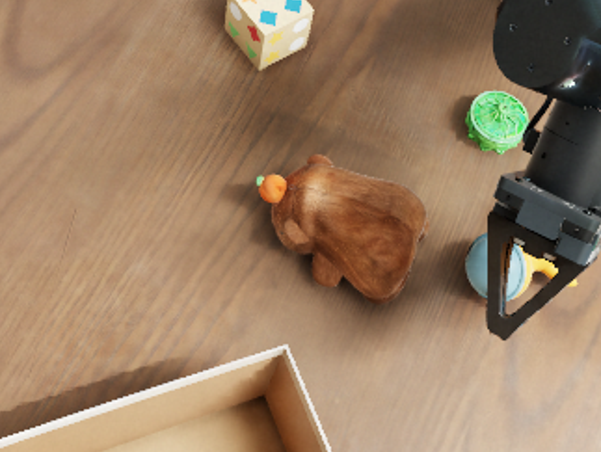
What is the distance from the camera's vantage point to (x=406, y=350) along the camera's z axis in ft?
2.62

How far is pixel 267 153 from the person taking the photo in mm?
859

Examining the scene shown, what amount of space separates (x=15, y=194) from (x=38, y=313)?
0.10m

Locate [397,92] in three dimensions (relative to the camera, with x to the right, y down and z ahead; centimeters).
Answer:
(8.2, -11.4, 90.3)

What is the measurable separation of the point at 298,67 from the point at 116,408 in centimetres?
35.8

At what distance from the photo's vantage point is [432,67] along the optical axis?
0.92 meters

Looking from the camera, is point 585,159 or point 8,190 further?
point 8,190

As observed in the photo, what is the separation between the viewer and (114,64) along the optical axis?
87.6cm

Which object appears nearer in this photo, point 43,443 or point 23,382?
point 43,443

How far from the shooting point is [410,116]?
89.4 centimetres

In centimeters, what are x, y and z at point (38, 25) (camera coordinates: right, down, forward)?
(-20.8, -16.0, 88.3)

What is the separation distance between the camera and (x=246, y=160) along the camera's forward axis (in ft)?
2.80

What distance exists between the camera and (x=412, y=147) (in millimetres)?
880

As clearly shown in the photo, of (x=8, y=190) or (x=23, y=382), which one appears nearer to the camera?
(x=23, y=382)

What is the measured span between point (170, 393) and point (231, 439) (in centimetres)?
9.2

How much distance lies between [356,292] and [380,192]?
0.294 ft

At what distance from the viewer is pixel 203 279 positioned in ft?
2.64
